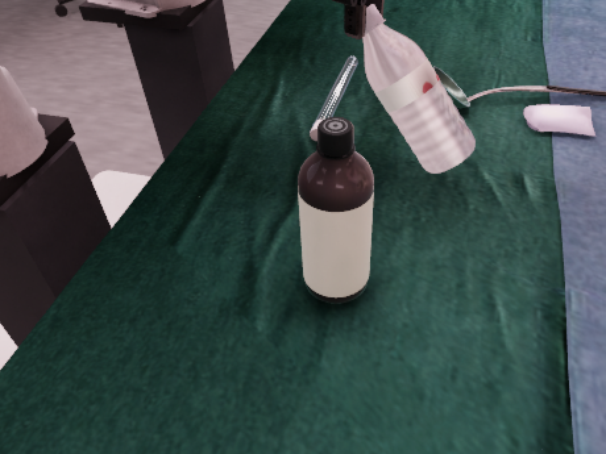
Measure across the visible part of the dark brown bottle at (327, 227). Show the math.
Real span ≈ 6.2 cm
Edge pixels: (300, 227), (371, 227)
Span in the image = 371 - 300 = 71 px
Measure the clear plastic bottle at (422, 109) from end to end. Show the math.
Real span ≈ 17.1 cm
Edge pixels: (371, 30), (458, 164)
Span in the image = √((458 - 371)² + (164 - 30)²) = 160 px
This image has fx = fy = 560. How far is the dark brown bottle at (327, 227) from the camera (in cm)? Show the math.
Depth = focal length · real span / span in the image = 560 · 6.2 / 71 = 48.9 cm
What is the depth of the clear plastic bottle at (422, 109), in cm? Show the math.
Depth = focal length · real span / span in the image = 560 · 17.1 / 160 = 59.9 cm
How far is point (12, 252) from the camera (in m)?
0.71
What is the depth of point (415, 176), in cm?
68.5
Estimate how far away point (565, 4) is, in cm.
105.7
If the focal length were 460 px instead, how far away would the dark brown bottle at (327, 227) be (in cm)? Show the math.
Depth = focal length · real span / span in the image = 460 · 6.2 / 71 = 40.2 cm
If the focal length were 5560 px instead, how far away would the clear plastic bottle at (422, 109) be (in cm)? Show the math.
Depth = focal length · real span / span in the image = 5560 · 17.1 / 160 = 594.2 cm
